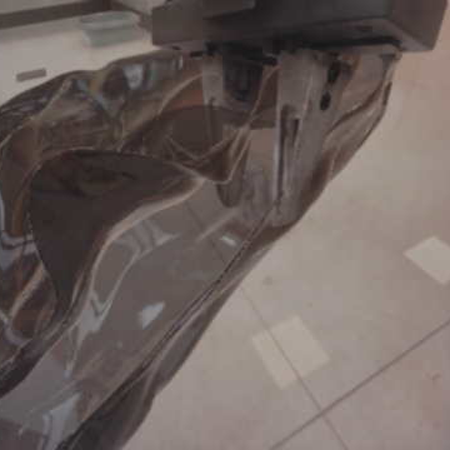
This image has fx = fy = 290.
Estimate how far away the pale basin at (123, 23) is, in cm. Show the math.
True span ≈ 28.6 cm
Opposite edges: (82, 32), (137, 24)
Apparent span = √((137 - 82)² + (32 - 24)²) = 56 px
Distance from the camera = focal length × true span / apparent span = 290 × 28.6 / 56 = 148.1 cm
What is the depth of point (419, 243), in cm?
45.9
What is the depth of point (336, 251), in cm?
46.0
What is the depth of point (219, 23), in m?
0.11
